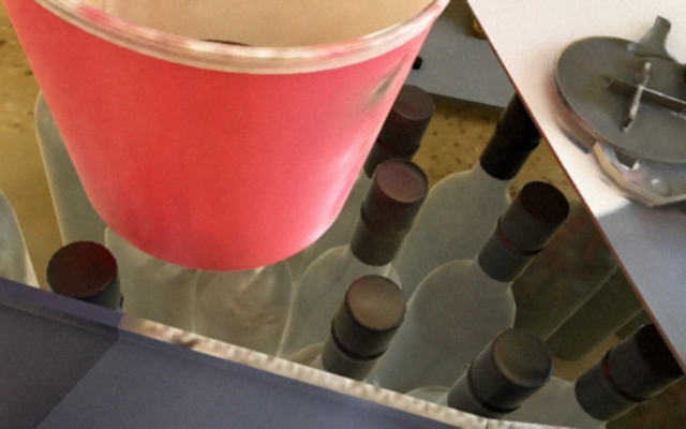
- What's the camera's distance to the dark disc located at column 642, row 106? (Unit: centimetres)
- ~37.0 centimetres
- camera to point column 383, row 182 distance pls
(Unit: centimetres)
- ~36.9 centimetres
- How far away does point column 351, row 161 sit from the point where this was shot? (Unit: centimetres)
- ~26.8 centimetres
- what depth is point column 109, row 393 at
(Unit: centimetres)
- ~25.8 centimetres
- I'd like the distance from the camera to point column 212, row 388. (Unit: centimetres)
- ~25.4 centimetres
